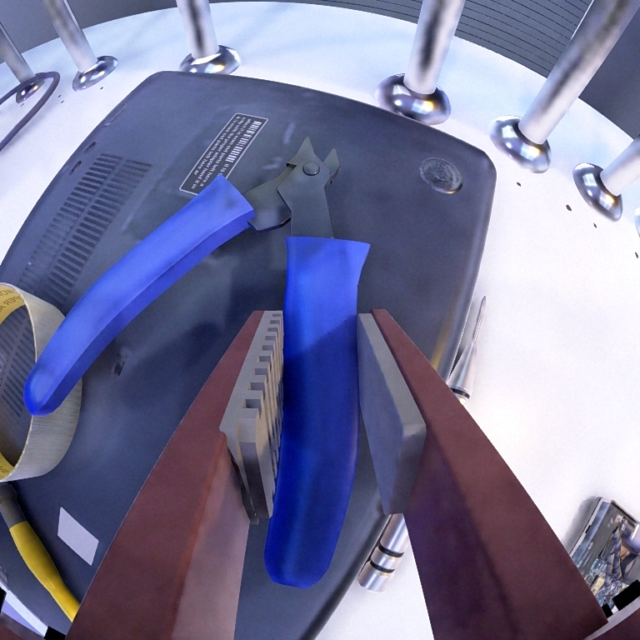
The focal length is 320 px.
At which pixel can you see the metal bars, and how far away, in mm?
(522,150), 150 mm

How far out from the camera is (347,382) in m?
0.07

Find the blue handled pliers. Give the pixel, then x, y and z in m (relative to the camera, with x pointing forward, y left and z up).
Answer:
[323,314], at (0.073, -0.001, 0.001)

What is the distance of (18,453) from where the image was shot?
0.09 meters

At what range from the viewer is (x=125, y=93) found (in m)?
0.18

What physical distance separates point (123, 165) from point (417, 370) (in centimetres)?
16.0

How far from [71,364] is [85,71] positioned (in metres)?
0.31

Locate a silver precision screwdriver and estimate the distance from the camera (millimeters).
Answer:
(393, 547), 97 millimeters

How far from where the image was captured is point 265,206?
0.09 metres

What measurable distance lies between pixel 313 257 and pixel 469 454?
59 mm

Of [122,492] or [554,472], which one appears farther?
[554,472]

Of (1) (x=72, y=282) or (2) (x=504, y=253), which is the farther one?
(2) (x=504, y=253)

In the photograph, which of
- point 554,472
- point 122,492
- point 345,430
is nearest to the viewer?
point 345,430

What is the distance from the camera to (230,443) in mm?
33

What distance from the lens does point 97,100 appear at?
177mm

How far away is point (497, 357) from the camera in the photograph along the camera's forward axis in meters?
0.13

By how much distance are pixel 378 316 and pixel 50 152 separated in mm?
280

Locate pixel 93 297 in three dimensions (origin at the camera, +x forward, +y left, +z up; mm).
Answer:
(74, 64, 7)

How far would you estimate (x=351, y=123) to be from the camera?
0.13 meters

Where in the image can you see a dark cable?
(35, 109)

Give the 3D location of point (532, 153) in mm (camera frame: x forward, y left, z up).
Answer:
(149, -134, 105)
